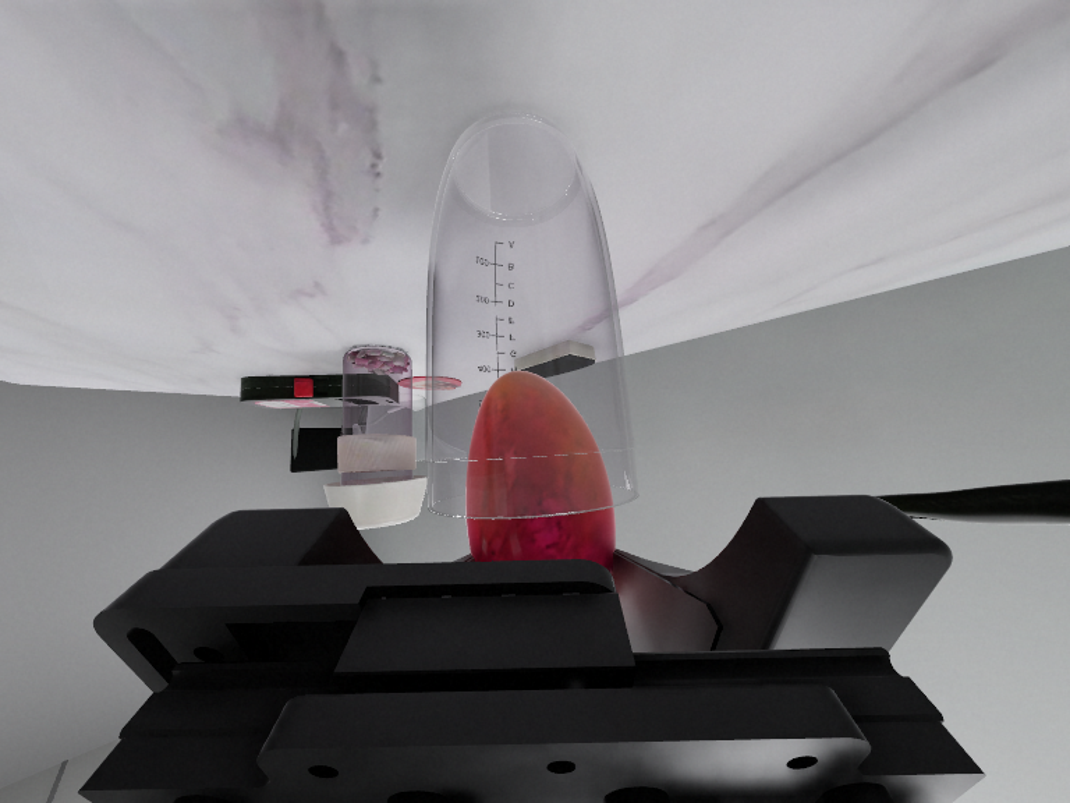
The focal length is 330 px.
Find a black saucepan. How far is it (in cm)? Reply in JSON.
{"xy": [1005, 498], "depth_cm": 13.1}
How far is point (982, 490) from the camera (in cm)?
13.6
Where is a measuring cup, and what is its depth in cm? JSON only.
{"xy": [548, 255], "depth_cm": 11.4}
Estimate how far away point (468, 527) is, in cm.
13.3
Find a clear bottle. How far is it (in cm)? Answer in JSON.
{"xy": [374, 409], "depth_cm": 38.3}
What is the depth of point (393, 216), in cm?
18.8
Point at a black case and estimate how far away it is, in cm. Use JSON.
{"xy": [279, 396], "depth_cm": 50.3}
